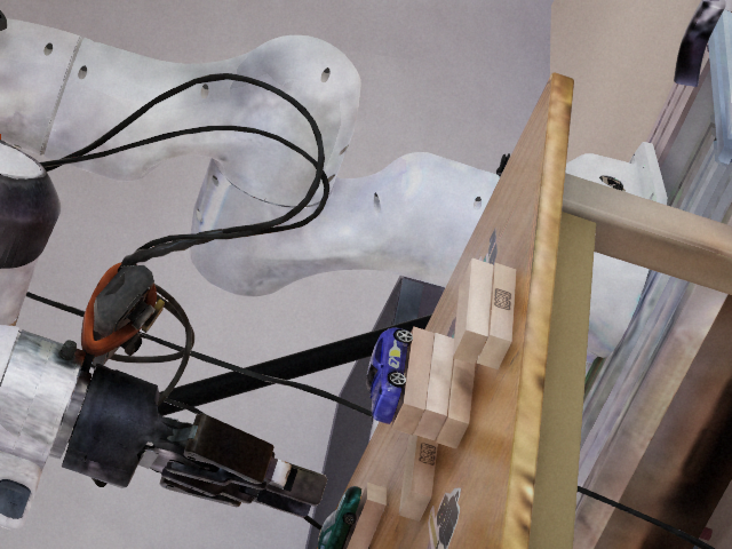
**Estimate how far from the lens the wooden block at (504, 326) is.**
Looking through the camera, the wooden block at (504, 326) is about 5.2 feet away.

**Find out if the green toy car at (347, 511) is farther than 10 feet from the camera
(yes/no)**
no

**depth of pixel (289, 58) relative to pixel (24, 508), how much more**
Pixel (289, 58) is more remote from the camera than pixel (24, 508) by 1.4 feet.

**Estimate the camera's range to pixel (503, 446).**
The range from the camera to pixel (503, 446) is 4.9 feet.

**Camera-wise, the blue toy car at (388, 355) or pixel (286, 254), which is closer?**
In this photo, of the blue toy car at (388, 355) and pixel (286, 254), the one closer to the camera is the blue toy car at (388, 355).

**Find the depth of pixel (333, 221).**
From the viewpoint of this photo, pixel (333, 221) is 7.3 feet away.

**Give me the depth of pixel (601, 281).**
Pixel (601, 281) has a depth from the camera of 7.3 feet.

